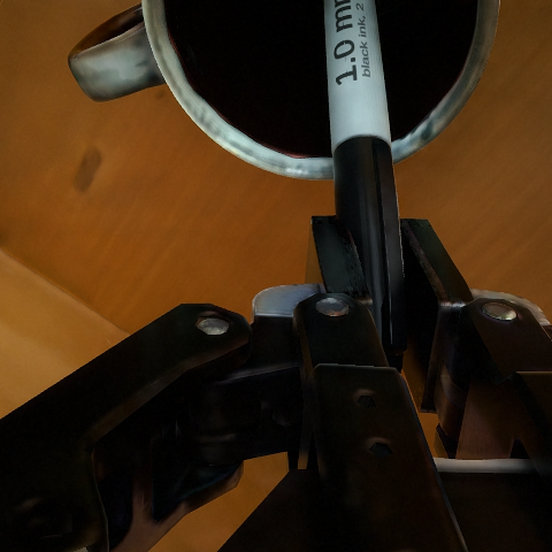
The three-part move needed to put the fingertips on the marker at (345,63) is 0.3 centimetres to the left, 3.5 centimetres up and 2.4 centimetres forward.
